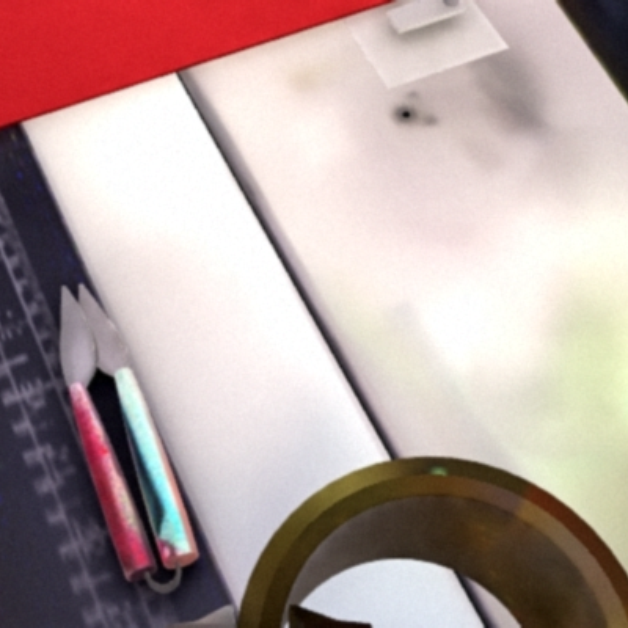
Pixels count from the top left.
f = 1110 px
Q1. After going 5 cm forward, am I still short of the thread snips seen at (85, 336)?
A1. Yep

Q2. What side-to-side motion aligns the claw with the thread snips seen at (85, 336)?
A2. 4.9 cm to the left

